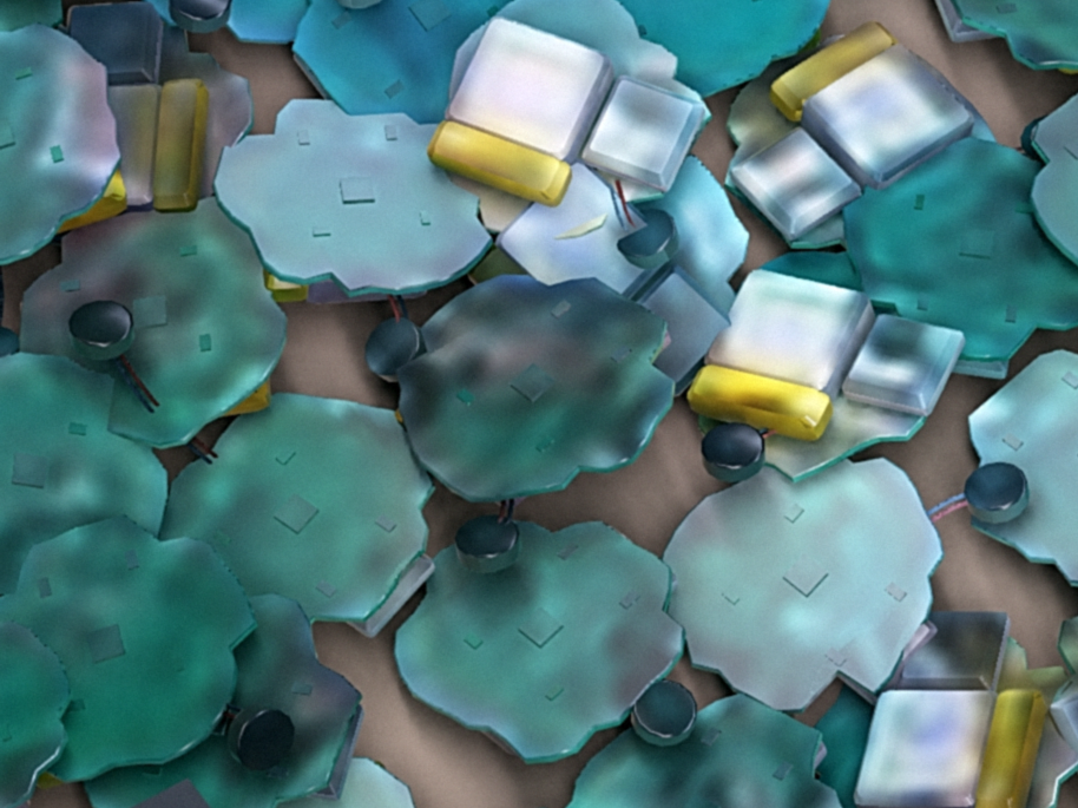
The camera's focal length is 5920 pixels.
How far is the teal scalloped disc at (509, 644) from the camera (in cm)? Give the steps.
Actual size ≈ 2.6 cm
Endpoints: (395, 660), (675, 621)
Size in the image = √((675 - 395)² + (660 - 621)²) = 283 px
Depth = focal length · actual size / size in the image = 5920 · 2.6 / 283 = 54.4 cm
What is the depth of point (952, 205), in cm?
56.7
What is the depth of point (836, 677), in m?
0.554
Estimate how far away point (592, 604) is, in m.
0.547
